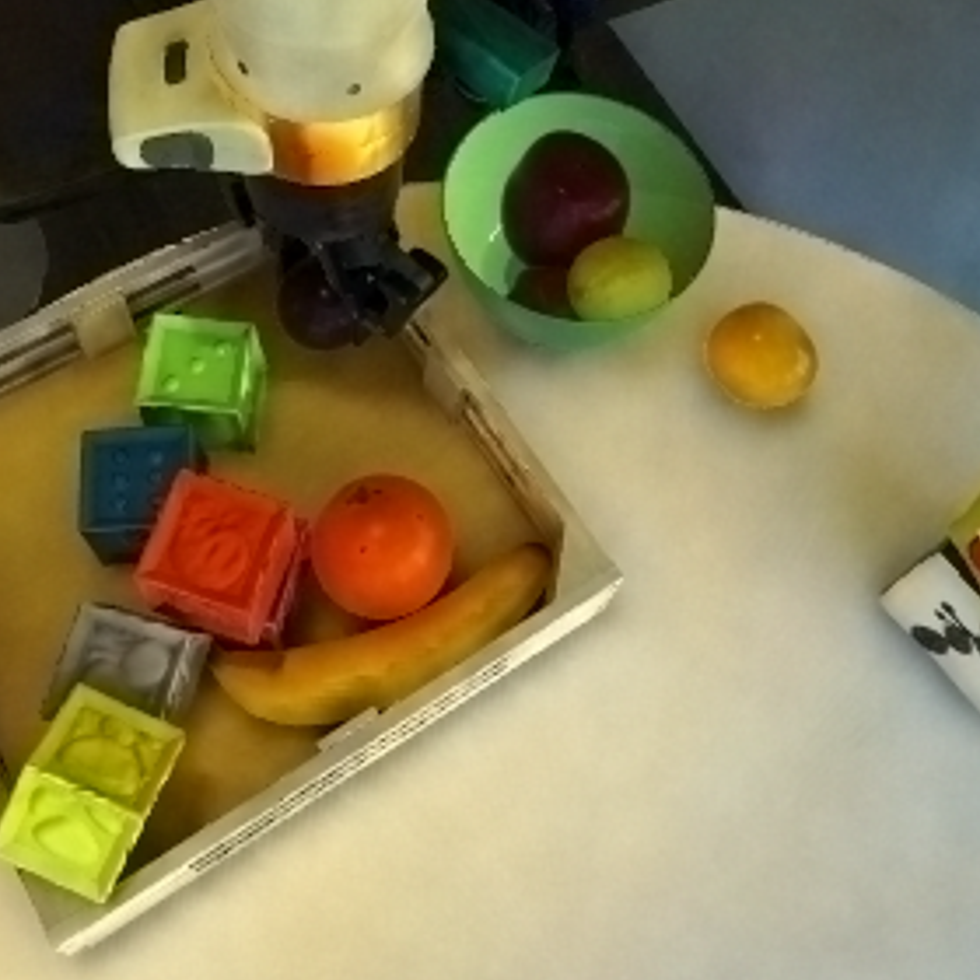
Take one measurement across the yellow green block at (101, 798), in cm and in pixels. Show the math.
Actual size ≈ 5.3 cm
Edge pixels: (28, 762), (146, 821)
Apparent size = √((146 - 28)² + (821 - 762)²) = 132 px
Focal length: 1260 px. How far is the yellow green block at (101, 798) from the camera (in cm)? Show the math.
Depth = focal length · actual size / apparent size = 1260 · 5.3 / 132 = 50.6 cm
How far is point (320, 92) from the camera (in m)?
0.479
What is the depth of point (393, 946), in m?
0.584
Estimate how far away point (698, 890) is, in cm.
60.6
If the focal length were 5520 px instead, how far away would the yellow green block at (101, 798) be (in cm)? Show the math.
Depth = focal length · actual size / apparent size = 5520 · 5.3 / 132 = 221.6 cm
